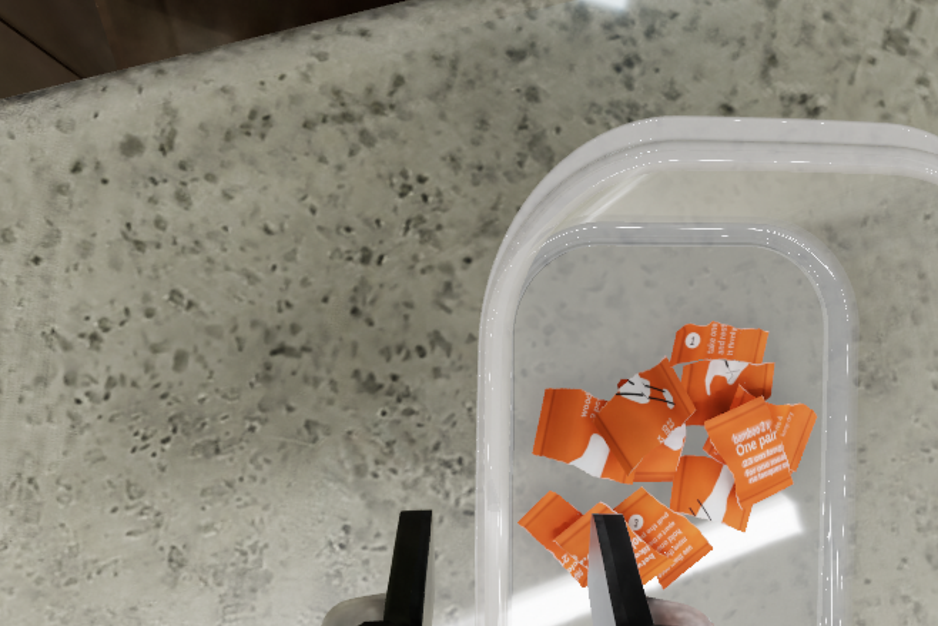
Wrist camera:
- the orange packet at column 750, row 427 alignment move from the tool axis: right by 66 mm, up by 10 mm
- camera range to the point at column 365, row 109: 200 mm
- Camera frame vertical offset sign from the tool axis for the point at column 365, row 109: up
- horizontal and vertical TCP correction for the point at column 900, row 93: right by 117 mm, up by 94 mm
- end-effector offset to the point at column 451, row 133: left by 14 mm, up by 85 mm, forward by 63 mm
- the orange packet at column 750, row 427 depth value: 205 mm
